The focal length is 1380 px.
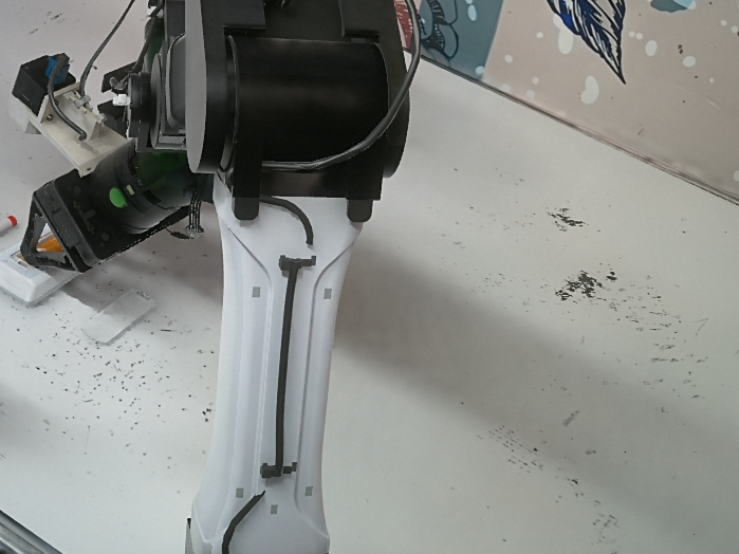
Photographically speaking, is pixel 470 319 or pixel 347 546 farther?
pixel 470 319

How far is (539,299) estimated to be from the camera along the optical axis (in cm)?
113.2

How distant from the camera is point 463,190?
1232 millimetres

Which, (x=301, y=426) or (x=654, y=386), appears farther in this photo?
(x=654, y=386)

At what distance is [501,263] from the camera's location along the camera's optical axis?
116.0 cm

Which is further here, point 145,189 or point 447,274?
point 447,274

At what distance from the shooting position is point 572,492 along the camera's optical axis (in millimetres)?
973

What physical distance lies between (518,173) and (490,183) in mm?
35

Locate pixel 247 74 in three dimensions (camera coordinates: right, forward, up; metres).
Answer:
(-0.052, 0.585, 0.086)

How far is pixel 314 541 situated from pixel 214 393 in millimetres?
329

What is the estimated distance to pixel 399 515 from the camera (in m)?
0.929

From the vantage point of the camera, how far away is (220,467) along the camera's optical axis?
0.662 m

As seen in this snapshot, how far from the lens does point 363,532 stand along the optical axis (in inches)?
35.94

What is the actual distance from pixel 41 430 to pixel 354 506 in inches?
8.60

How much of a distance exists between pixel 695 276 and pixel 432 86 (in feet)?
1.091

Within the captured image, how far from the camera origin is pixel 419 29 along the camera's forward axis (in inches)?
23.08

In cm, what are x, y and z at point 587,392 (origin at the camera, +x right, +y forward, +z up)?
(16.5, 105.5, -8.8)
